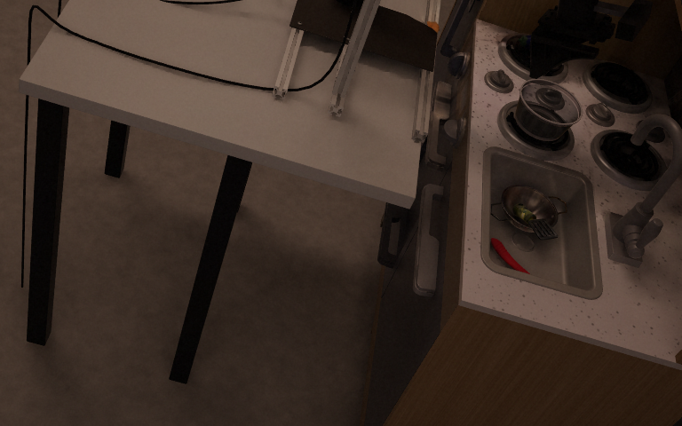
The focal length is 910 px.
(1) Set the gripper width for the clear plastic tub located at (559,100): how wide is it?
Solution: 0.09 m.
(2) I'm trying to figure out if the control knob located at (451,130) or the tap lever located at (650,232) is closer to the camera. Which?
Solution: The tap lever.
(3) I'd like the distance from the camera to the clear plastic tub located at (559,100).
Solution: 1.50 m.
